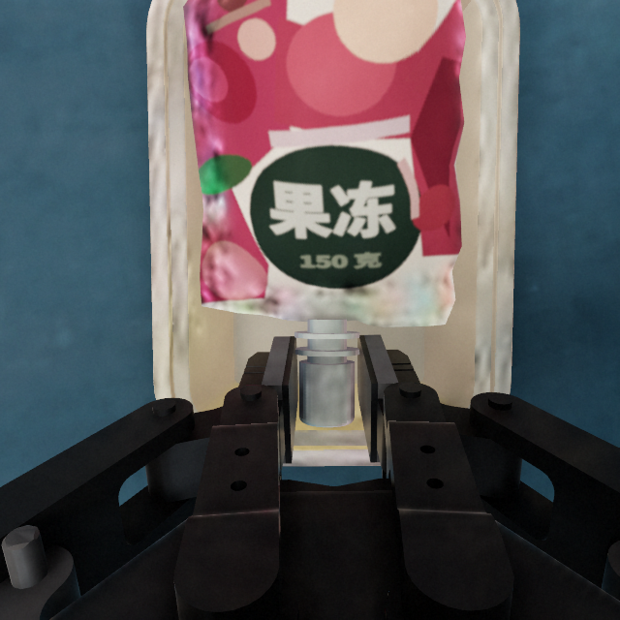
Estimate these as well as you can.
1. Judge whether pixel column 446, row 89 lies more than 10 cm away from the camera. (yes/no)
Yes
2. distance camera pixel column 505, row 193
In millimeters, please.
The depth is 181 mm.
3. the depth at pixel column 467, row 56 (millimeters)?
The depth is 190 mm.
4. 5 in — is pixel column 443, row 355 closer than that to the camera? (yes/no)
No
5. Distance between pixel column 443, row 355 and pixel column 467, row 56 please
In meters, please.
Close to 0.115 m.
